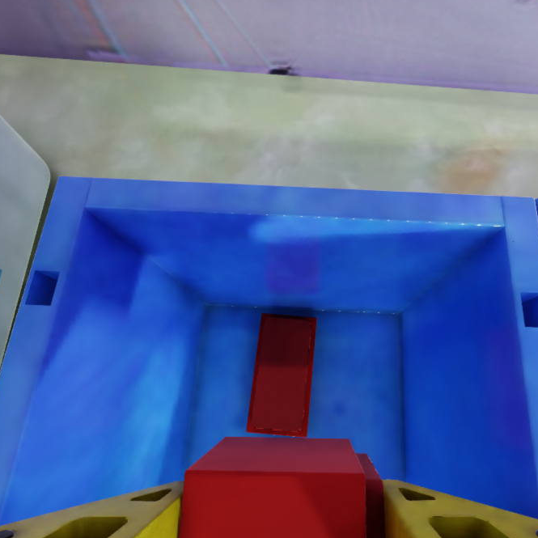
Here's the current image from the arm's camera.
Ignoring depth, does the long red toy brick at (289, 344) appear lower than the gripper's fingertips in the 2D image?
No.
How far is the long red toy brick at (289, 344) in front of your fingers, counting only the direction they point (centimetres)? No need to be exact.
Close to 9 cm.
